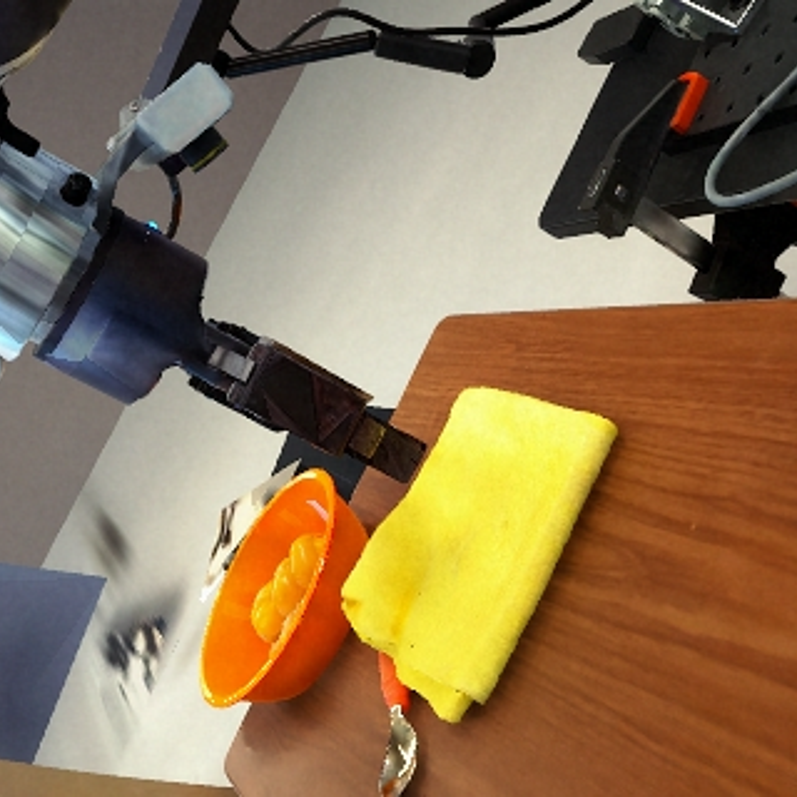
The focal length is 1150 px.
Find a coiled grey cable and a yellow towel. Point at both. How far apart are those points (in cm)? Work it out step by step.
Coiled grey cable: at (788, 83), depth ≈ 58.9 cm
Yellow towel: at (489, 584), depth ≈ 55.2 cm
Gap across the image ≈ 29.5 cm
Depth gap = 58.9 − 55.2 = 3.7 cm
Straight-line distance = √(gap across the image² + depth gap²) = √(29.5² + 3.7²) = 29.7 cm
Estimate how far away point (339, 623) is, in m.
0.680
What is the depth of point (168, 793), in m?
0.732
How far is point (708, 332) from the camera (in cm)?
51.6
